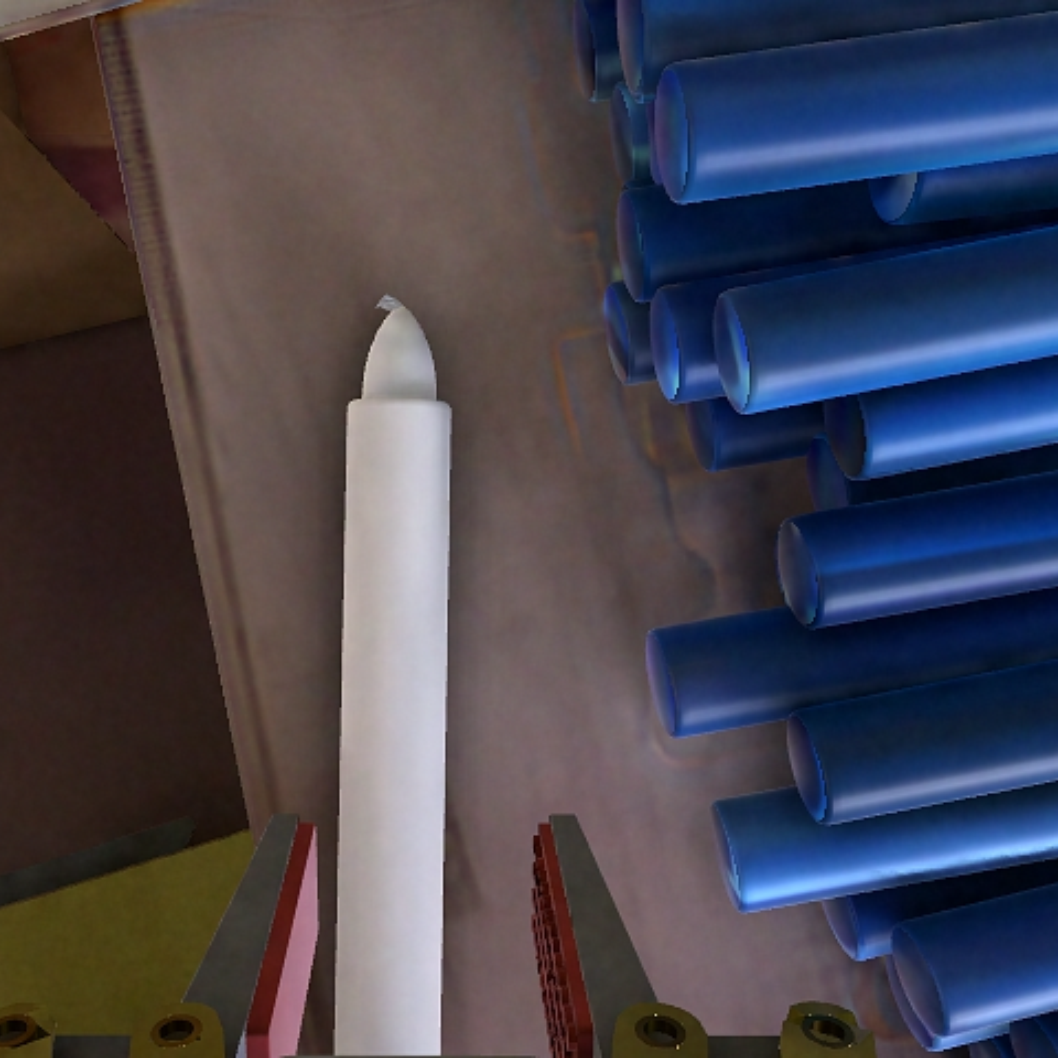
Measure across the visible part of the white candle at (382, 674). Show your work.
Real size ≈ 2.3 cm
Edge pixels: (341, 674), (447, 676)
Size in pixels = √((447 - 341)² + (676 - 674)²) = 106 px
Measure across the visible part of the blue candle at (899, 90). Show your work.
Real size ≈ 2.2 cm
Edge pixels: (892, 33), (911, 171)
Size in pixels = √((911 - 892)² + (171 - 33)²) = 139 px
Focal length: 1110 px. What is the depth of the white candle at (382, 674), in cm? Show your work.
Distance from the camera = focal length · real size / size in pixels = 1110 · 2.3 / 106 = 24.1 cm
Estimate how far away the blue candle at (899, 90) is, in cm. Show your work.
Distance from the camera = focal length · real size / size in pixels = 1110 · 2.2 / 139 = 17.6 cm
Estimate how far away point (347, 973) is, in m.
0.239
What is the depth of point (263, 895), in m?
0.169
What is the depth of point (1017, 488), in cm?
21.9
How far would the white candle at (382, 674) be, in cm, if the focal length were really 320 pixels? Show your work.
Distance from the camera = focal length · real size / size in pixels = 320 · 2.3 / 106 = 6.9 cm
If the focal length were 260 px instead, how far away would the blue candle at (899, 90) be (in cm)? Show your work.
Distance from the camera = focal length · real size / size in pixels = 260 · 2.2 / 139 = 4.1 cm
